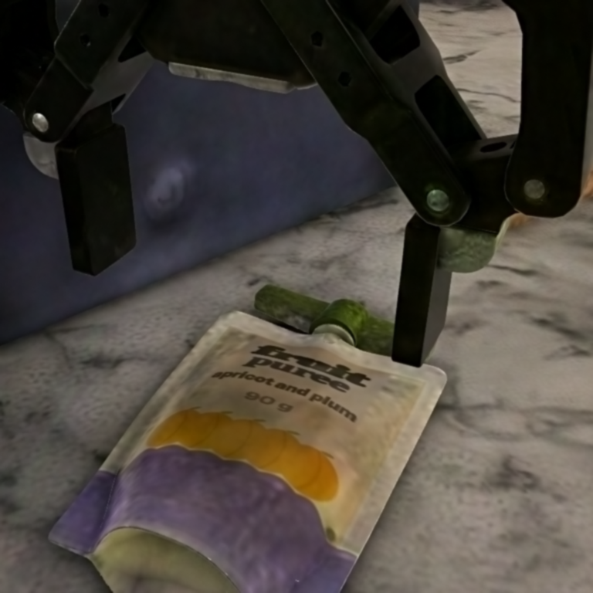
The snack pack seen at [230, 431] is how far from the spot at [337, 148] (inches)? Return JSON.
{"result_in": 7.1}
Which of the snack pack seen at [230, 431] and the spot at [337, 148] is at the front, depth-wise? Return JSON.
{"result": "snack pack seen at [230, 431]"}
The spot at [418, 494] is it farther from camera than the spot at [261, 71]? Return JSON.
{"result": true}
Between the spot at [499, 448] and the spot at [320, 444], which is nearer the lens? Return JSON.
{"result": "spot at [320, 444]"}
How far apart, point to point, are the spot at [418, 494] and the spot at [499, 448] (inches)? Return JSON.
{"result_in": 1.3}
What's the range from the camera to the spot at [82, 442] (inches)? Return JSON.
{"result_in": 9.8}
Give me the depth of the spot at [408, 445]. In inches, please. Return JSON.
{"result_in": 9.1}
